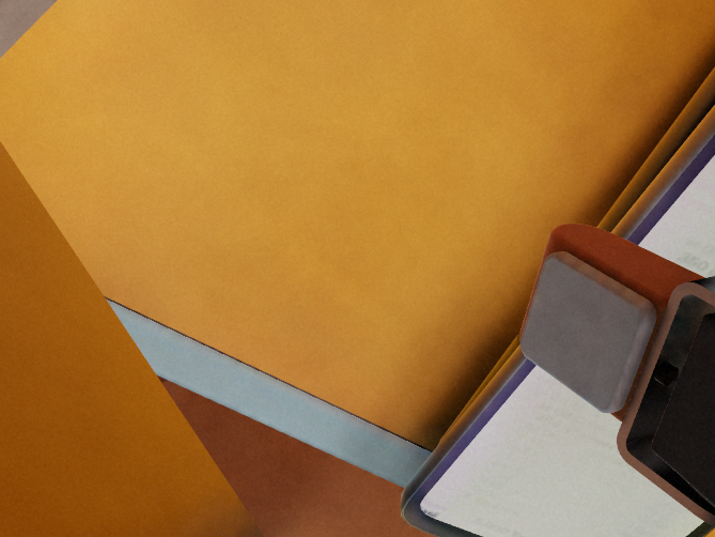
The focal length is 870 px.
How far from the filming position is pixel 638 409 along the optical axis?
15.2 centimetres

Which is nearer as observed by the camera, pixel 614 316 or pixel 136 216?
pixel 614 316

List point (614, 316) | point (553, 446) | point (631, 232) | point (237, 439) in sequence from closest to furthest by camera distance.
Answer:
point (614, 316) → point (631, 232) → point (553, 446) → point (237, 439)

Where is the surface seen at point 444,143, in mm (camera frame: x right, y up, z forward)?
(20, 29, 206)

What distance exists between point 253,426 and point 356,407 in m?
0.816

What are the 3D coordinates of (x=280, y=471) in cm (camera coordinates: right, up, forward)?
(-9.7, -25.6, 110.0)

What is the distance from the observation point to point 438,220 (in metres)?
0.219

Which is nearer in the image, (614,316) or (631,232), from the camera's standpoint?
(614,316)

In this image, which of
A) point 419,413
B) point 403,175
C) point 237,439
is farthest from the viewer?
point 237,439

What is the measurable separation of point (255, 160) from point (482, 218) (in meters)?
0.058

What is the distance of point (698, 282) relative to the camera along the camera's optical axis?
140mm

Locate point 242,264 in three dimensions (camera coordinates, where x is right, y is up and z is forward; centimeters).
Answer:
(-3.1, 0.1, 23.3)

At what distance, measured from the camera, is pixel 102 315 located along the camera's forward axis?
0.045 m

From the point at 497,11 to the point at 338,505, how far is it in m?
1.013

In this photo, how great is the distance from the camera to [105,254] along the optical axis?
0.236 meters

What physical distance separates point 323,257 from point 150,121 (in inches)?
2.19

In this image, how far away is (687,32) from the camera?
18.4cm

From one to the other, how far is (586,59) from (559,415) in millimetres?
90

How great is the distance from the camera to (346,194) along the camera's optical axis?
0.711ft

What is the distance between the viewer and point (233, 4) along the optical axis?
190 millimetres

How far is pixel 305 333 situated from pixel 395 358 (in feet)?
0.088

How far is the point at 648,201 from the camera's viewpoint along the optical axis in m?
0.185

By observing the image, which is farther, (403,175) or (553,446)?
(553,446)
